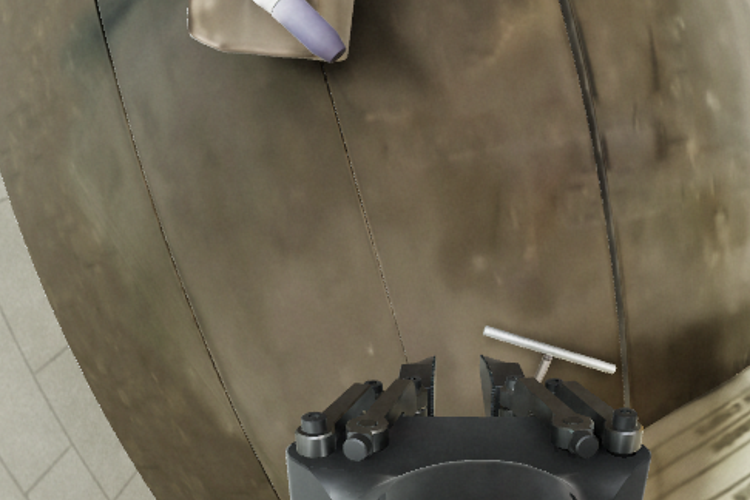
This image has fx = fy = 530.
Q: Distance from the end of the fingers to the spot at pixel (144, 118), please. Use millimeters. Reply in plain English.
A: It's 268mm.
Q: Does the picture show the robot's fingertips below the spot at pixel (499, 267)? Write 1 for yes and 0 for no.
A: 1.
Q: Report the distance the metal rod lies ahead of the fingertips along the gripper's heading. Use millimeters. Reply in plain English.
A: Around 106mm to go.
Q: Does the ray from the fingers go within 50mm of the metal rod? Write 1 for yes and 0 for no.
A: 0
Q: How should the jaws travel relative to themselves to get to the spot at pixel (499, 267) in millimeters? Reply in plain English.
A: Approximately 29mm right, 31mm up and 102mm forward.
